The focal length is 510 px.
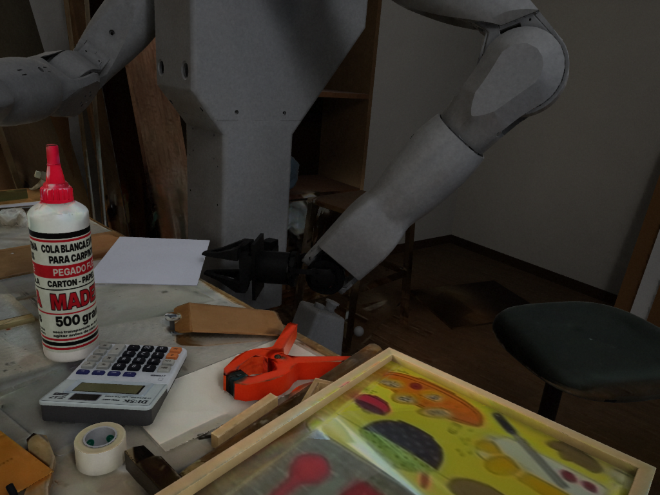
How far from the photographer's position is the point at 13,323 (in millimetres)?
667

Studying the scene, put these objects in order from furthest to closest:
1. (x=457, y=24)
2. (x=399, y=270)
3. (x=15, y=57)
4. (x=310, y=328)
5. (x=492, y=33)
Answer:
1. (x=399, y=270)
2. (x=310, y=328)
3. (x=15, y=57)
4. (x=457, y=24)
5. (x=492, y=33)

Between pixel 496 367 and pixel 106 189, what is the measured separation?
1889mm

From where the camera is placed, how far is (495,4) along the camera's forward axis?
66.7 cm

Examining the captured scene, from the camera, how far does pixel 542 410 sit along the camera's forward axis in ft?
4.210

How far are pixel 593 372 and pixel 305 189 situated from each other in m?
1.915

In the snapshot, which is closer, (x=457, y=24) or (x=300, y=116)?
(x=457, y=24)

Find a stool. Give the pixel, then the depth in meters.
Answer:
[550, 345], 1.130 meters

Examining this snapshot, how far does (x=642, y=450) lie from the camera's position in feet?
6.262

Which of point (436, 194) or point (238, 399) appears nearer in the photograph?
point (238, 399)

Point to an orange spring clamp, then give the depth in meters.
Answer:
(276,374), 0.565 meters

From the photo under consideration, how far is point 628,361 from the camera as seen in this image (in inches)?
42.96

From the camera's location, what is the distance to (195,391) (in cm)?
56.4

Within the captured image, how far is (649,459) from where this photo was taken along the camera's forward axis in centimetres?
186.4

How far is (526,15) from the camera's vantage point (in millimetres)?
665

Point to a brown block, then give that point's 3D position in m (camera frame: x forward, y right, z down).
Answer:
(229, 318), at (0.706, -0.138, 0.097)

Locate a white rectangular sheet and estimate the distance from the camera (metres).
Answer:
[118,267], 0.872 metres

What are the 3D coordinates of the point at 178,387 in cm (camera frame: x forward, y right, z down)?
(56.8, -16.8, 15.5)

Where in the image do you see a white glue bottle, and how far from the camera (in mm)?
(67,273), 565 mm

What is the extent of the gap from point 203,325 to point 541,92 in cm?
53.4

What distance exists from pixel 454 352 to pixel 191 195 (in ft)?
5.789

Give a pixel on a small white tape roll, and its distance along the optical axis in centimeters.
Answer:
(102, 441), 46.9 centimeters

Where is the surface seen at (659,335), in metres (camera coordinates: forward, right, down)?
(1.221, 0.785, 0.210)
